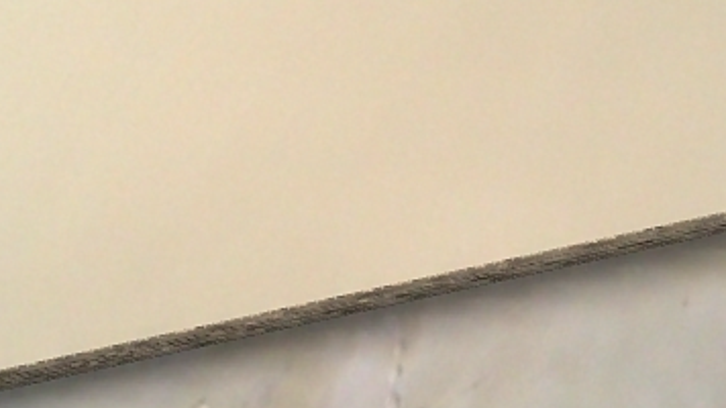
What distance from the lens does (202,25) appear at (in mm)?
244

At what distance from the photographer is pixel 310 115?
23.9cm

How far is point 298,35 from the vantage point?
24.3 cm

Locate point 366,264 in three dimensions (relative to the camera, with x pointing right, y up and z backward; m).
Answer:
(0.000, -0.009, -0.231)

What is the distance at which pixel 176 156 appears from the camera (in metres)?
0.237

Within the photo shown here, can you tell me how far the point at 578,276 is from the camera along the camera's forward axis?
0.241 meters

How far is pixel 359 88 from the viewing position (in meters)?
0.240

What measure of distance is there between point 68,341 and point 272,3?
0.060 meters

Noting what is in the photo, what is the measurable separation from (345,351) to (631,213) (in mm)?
47

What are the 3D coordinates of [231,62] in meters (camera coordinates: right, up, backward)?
(-0.020, 0.021, -0.242)

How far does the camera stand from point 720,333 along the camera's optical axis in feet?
0.781

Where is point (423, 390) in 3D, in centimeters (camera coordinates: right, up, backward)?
(0.9, -2.7, -23.6)

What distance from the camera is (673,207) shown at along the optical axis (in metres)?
0.233

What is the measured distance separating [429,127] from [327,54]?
0.019 metres

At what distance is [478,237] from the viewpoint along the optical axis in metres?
0.232
